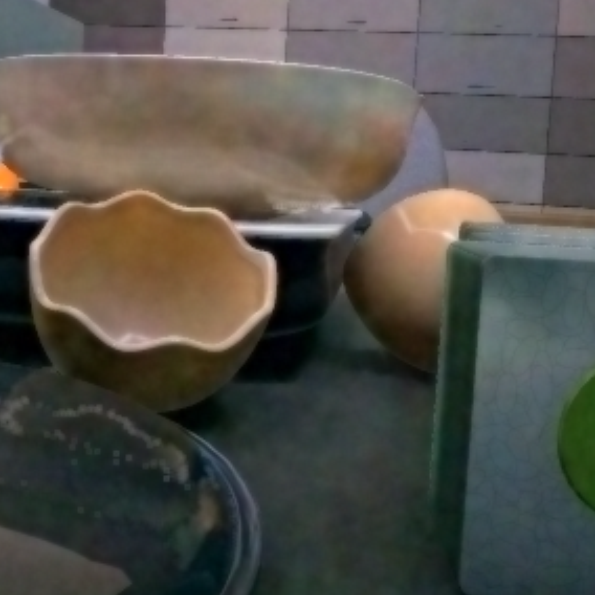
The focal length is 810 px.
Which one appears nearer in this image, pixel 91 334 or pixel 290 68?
pixel 91 334

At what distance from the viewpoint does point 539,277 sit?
0.084m

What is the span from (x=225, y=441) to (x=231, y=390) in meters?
0.031

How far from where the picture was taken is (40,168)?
7.29 inches

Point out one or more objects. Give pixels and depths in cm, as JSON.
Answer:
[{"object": "toy frying pan", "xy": [141, 107], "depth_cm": 16.7}]

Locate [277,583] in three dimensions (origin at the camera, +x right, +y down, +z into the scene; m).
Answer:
(-0.002, 0.030, 0.090)

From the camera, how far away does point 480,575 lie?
0.089 metres

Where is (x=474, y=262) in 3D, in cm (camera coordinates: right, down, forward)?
(1.9, -0.4, 8.8)

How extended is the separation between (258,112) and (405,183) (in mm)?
977

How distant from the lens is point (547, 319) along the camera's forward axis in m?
0.085

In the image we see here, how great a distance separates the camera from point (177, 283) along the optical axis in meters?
0.164

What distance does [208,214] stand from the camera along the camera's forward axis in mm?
157

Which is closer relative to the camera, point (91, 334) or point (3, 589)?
point (3, 589)

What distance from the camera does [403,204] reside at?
0.616 ft

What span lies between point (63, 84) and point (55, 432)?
0.102 metres

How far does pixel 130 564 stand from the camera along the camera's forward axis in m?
0.070

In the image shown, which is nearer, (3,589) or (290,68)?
(3,589)

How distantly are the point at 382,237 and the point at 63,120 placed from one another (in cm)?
7.6
